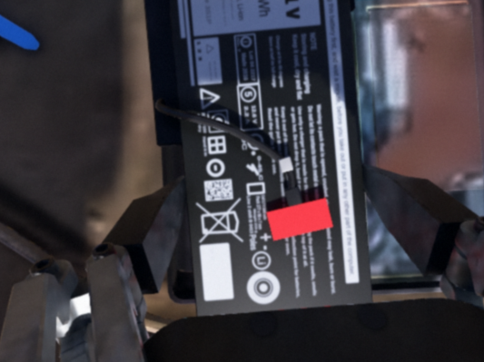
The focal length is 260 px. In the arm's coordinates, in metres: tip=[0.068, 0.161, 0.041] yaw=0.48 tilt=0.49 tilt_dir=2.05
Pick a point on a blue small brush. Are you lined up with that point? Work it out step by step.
Blue small brush: at (27, 43)
Spot straight below the gripper: (267, 172)
Error right in the image ≈ -0.155 m
Error up in the image ≈ 0.099 m
Image right, in the arm's axes = (cos(yaw), sin(yaw)) = (cos(0.48), sin(0.48)) = (0.887, 0.462)
Image up, in the arm's axes = (-sin(yaw), cos(yaw)) = (-0.462, 0.887)
Move = error right · image right + error up · image up = -0.155 · (0.887, 0.462) + 0.099 · (-0.462, 0.887) = (-0.183, 0.016) m
New position = tip + move = (0.068, 0.161) + (-0.183, 0.016) = (-0.115, 0.177) m
Distance to move = √((-0.183)² + 0.016²) = 0.184 m
Lined up (within 0.02 m)? 0.184 ≥ 0.02, so no
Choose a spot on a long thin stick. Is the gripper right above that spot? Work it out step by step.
Long thin stick: at (27, 246)
Spot straight below the gripper: (267, 172)
Error right in the image ≈ -0.159 m
Error up in the image ≈ -0.037 m
Image right, in the arm's axes = (cos(yaw), sin(yaw)) = (cos(0.48), sin(0.48)) = (0.887, 0.462)
Image up, in the arm's axes = (-sin(yaw), cos(yaw)) = (-0.462, 0.887)
Move = error right · image right + error up · image up = -0.159 · (0.887, 0.462) + (-0.037) · (-0.462, 0.887) = (-0.124, -0.106) m
New position = tip + move = (0.068, 0.161) + (-0.124, -0.106) = (-0.056, 0.055) m
Distance to move = √((-0.124)² + (-0.106)²) = 0.163 m
Lined up (within 0.02 m)? 0.163 ≥ 0.02, so no
